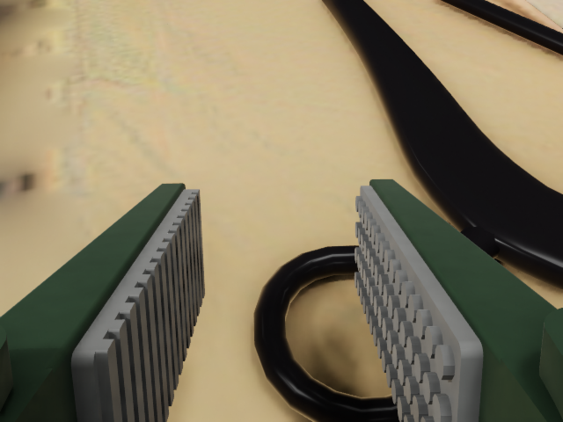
depth diff pixel (x=133, y=245) - pixel (x=60, y=347): 0.03 metres.
pixel (x=12, y=365) camera range: 0.05 metres.
real distance the black plastic hanger at (x=479, y=168) to pixel (x=12, y=365): 0.15 metres.
more remote of pixel (x=114, y=250) and the black plastic hanger at (x=479, y=168): The black plastic hanger at (x=479, y=168).
sensor-to-pixel (x=543, y=343) distance: 0.04 metres.
depth order pixel (x=449, y=150) vs pixel (x=362, y=21) - farther: Pixel (x=362, y=21).
3D dist pixel (x=133, y=245) to pixel (x=60, y=347): 0.03 metres.
measured distance pixel (x=114, y=250) to pixel (x=362, y=21): 0.19 metres.
